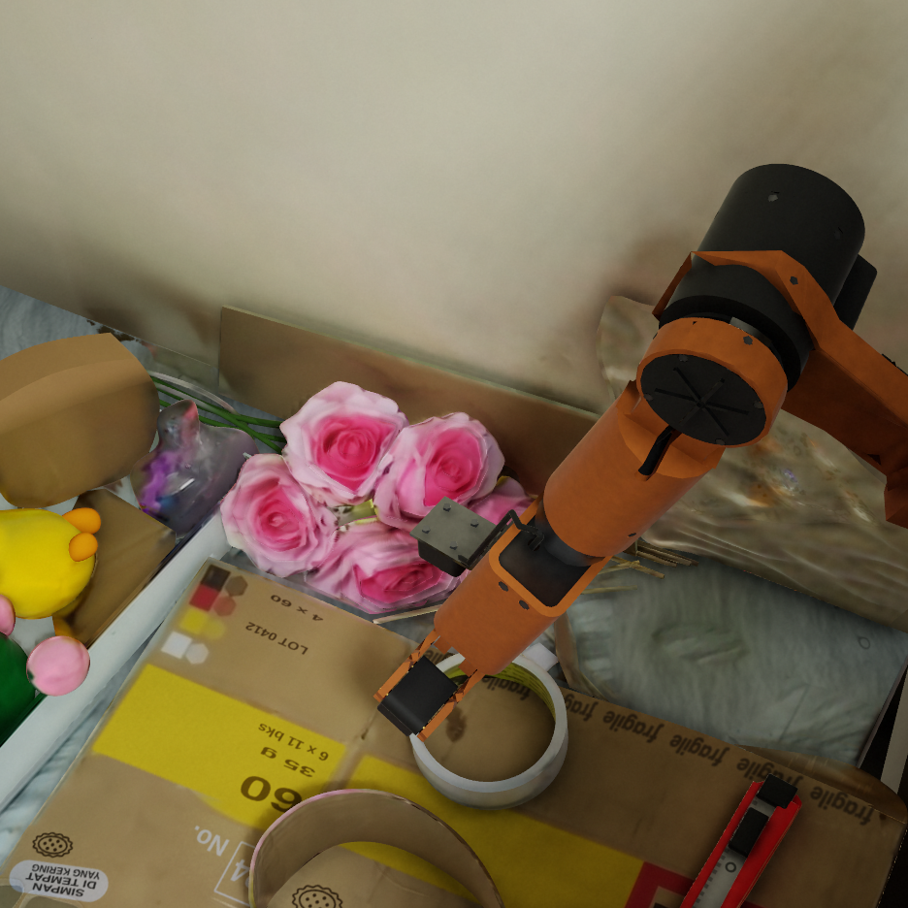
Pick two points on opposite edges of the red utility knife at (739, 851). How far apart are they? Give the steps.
Real size ≈ 2.8 cm
Edge pixels: (719, 840), (765, 866)
Apparent size = √((765 − 719)² + (866 − 840)²) = 53 px
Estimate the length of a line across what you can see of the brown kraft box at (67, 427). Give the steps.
Real size ≈ 10.2 cm
Edge pixels: (35, 345), (92, 488)
Apparent size = √((92 − 35)² + (488 − 345)²) = 154 px
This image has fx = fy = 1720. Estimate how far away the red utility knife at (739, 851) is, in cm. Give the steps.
Depth = focal length × real size / apparent size = 1720 × 2.8 / 53 = 90.9 cm
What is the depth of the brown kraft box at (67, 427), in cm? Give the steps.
Depth = focal length × real size / apparent size = 1720 × 10.2 / 154 = 113.9 cm
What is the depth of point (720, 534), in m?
1.06
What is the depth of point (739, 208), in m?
0.63
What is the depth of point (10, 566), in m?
1.06
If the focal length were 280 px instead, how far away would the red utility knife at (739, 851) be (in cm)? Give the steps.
Depth = focal length × real size / apparent size = 280 × 2.8 / 53 = 14.8 cm
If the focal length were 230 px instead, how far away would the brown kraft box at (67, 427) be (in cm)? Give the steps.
Depth = focal length × real size / apparent size = 230 × 10.2 / 154 = 15.2 cm
